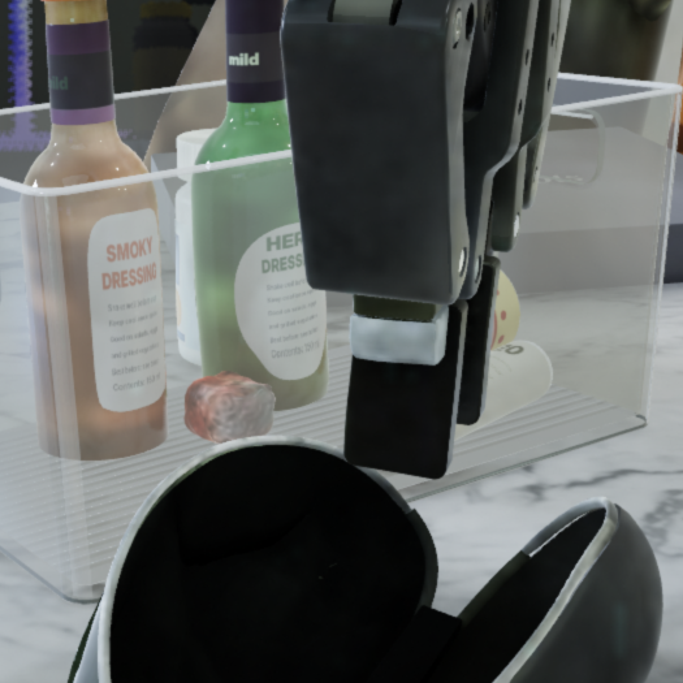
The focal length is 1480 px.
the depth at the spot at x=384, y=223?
It's roughly 25.7 cm from the lens.
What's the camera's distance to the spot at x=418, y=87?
That's 23.6 cm.
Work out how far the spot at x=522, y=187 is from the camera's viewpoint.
The spot at x=522, y=187 sits about 32.4 cm away.
